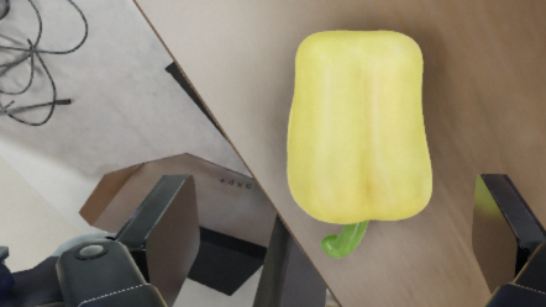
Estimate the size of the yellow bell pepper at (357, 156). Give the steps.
Actual span ≈ 6.4 cm
Opposite edges: (347, 30), (364, 231)
Span in pixels = sqrt((364 - 347)^2 + (231 - 30)^2) = 202 px
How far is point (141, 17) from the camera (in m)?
0.90
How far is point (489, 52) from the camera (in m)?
0.20
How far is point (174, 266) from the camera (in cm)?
13.2
